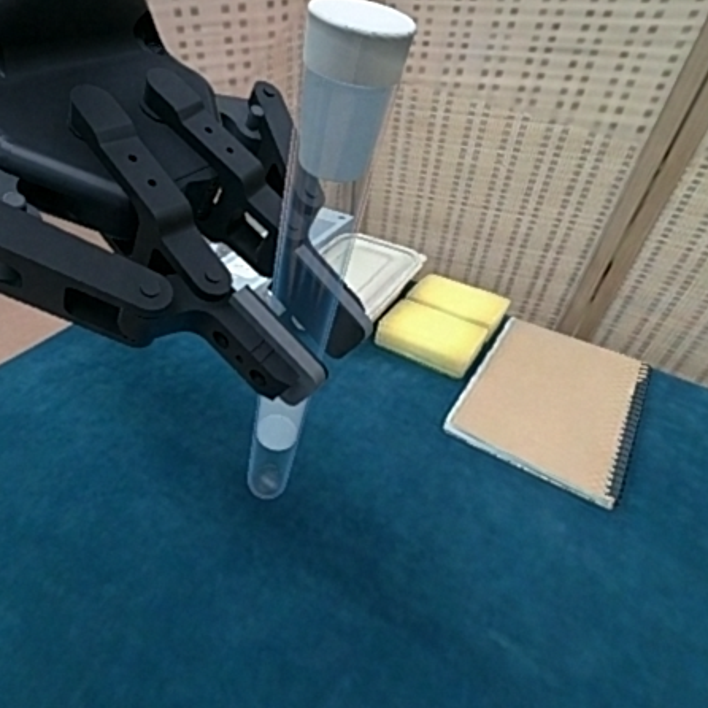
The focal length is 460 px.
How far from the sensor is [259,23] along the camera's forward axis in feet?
1.983

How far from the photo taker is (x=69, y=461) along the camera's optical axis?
396mm

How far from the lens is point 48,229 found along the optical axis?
107 mm

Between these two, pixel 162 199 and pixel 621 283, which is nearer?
pixel 162 199

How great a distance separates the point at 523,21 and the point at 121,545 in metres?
0.853

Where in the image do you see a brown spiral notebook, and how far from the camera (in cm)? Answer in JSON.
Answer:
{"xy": [554, 389], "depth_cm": 49.6}

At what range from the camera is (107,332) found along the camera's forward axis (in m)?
0.124

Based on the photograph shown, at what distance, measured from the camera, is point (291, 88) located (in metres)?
0.682

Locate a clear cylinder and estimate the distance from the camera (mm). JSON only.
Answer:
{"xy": [335, 142], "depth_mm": 96}

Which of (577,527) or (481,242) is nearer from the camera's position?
(577,527)

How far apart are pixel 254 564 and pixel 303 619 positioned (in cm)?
5.5

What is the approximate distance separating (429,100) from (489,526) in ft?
2.342

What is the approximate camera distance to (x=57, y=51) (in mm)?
127

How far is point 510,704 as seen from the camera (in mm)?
296

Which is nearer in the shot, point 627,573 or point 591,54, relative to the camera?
point 627,573

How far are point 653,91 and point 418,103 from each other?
339 mm

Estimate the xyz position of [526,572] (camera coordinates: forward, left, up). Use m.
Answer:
(0.361, -0.129, -0.168)

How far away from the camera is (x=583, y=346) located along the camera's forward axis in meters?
0.553

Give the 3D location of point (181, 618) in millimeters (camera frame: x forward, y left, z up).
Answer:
(311, 125, -191)
